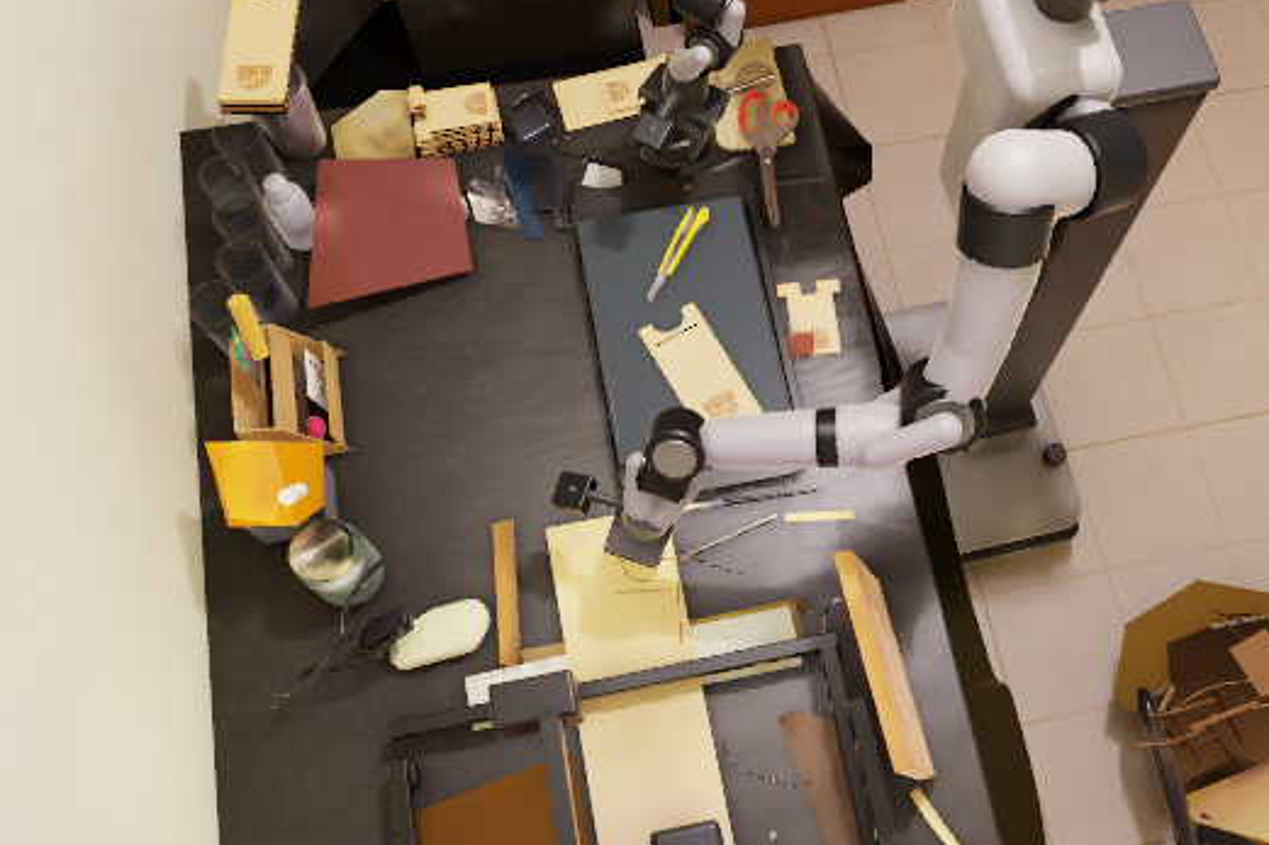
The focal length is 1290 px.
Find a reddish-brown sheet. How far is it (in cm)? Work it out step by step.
Position in the image: (386, 215)
Opposite edges: (311, 235), (462, 212)
Apparent size = sqrt((462 - 311)^2 + (235 - 212)^2) = 153 px
Actual size: about 19.7 cm
Depth = focal length * actual size / apparent size = 1290 * 19.7 / 153 = 166.1 cm
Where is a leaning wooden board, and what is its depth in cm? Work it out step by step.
Position in the image: (873, 622)
Opposite edges: (850, 550), (916, 779)
Apparent size = sqrt((916 - 850)^2 + (779 - 550)^2) = 238 px
Actual size: about 26.4 cm
Depth = focal length * actual size / apparent size = 1290 * 26.4 / 238 = 143.1 cm
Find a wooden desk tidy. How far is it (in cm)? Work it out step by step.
Position in the image: (283, 398)
Opposite edges: (231, 377), (338, 371)
Apparent size = sqrt((338 - 231)^2 + (377 - 371)^2) = 107 px
Actual size: about 13.8 cm
Depth = focal length * actual size / apparent size = 1290 * 13.8 / 107 = 166.4 cm
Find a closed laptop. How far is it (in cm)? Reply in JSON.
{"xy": [639, 249], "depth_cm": 174.0}
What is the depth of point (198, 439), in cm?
164.6
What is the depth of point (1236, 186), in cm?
274.0
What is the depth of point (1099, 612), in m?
2.395
